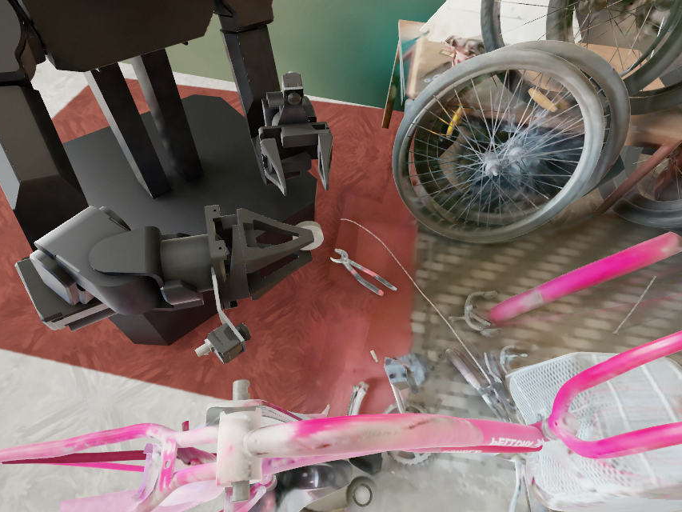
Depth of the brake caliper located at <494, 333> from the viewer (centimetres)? 106.1 cm
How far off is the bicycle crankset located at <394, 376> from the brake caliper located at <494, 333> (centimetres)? 34.4 cm
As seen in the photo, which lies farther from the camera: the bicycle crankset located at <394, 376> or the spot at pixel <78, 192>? the bicycle crankset located at <394, 376>
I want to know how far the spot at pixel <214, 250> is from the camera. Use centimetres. 33.4 cm
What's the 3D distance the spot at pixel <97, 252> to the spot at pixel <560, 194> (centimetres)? 118.4 cm
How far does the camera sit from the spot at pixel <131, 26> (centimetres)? 58.2 cm
